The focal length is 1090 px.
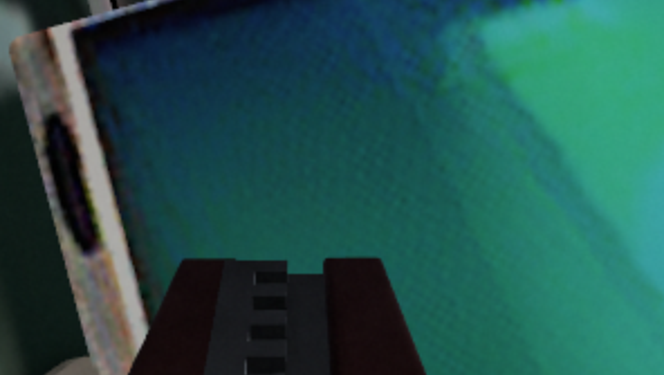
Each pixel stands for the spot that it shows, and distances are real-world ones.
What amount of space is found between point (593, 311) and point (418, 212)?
2.30 inches

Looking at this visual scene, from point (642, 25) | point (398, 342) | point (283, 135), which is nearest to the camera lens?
point (398, 342)

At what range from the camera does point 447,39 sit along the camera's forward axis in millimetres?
316

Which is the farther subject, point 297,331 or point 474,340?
point 474,340

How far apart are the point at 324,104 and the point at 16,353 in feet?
0.835

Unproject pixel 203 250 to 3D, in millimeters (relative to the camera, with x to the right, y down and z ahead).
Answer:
(-40, 19, 337)

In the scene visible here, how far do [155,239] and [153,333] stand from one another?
0.933 ft

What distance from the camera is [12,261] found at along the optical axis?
20.42 inches

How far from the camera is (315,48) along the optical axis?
324 millimetres

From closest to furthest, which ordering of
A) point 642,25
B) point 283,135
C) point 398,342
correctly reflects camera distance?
point 398,342 < point 642,25 < point 283,135

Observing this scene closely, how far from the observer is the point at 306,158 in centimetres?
32.8

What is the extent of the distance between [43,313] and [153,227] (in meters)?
0.218

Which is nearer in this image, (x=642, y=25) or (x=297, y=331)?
(x=297, y=331)

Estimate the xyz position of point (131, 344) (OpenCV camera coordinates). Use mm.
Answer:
(-64, 50, 345)

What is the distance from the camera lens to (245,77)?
32.8cm

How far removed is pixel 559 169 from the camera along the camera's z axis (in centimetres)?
31.5

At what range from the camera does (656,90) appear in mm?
308

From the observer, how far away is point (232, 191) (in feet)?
1.094

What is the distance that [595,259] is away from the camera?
0.316 metres

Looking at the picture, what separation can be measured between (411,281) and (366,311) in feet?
0.875

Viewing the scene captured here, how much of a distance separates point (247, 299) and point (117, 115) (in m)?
0.283

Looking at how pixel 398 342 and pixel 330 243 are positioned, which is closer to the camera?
pixel 398 342

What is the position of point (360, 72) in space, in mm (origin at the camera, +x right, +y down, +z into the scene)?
(8, -34, 322)
